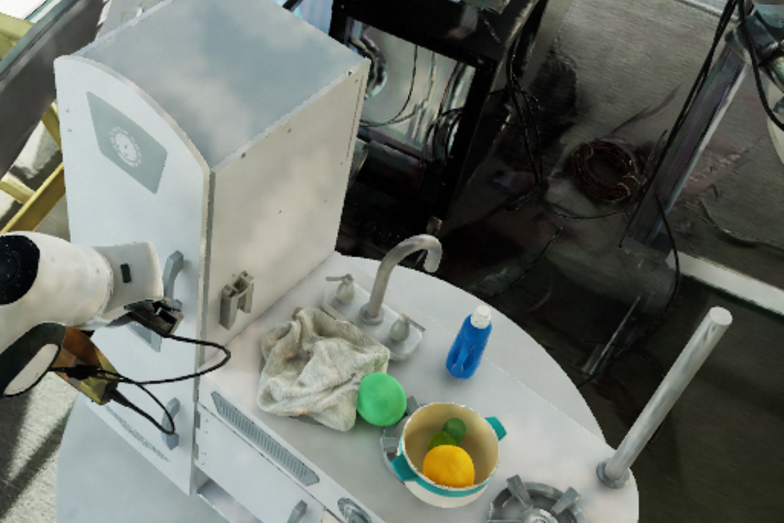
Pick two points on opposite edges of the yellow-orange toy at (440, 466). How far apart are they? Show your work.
Physical span ≈ 6.2 cm
Edge pixels: (423, 466), (473, 466)
Span in the image = 473 - 423 = 50 px
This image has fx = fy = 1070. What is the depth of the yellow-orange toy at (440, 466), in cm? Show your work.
Distance = focal length × physical span / span in the image = 1070 × 6.2 / 50 = 132.7 cm
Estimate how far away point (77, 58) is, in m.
1.239
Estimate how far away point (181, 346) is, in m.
1.466
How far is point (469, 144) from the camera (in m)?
2.908
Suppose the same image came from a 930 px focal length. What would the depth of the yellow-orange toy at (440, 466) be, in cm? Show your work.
Distance = focal length × physical span / span in the image = 930 × 6.2 / 50 = 115.3 cm
